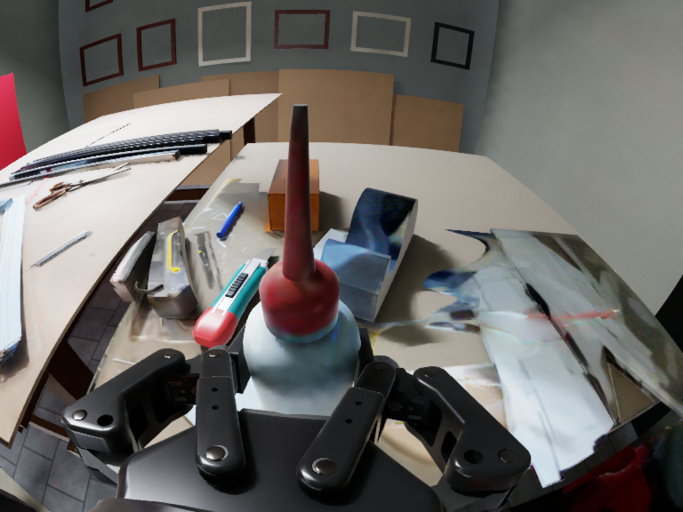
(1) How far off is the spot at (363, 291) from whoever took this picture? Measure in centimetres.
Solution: 25.9
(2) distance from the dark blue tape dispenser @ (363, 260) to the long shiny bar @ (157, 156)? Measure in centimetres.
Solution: 49.6
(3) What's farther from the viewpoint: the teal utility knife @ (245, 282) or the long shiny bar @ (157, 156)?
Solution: long shiny bar
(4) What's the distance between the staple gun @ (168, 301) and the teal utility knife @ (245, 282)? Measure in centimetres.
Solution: 7.8
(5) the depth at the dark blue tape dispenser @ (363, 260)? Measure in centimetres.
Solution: 26.4
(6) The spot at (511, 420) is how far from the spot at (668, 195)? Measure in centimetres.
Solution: 147.6
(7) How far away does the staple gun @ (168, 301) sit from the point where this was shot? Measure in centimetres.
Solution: 24.5
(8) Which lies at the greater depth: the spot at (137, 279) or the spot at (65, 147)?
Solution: spot at (65, 147)
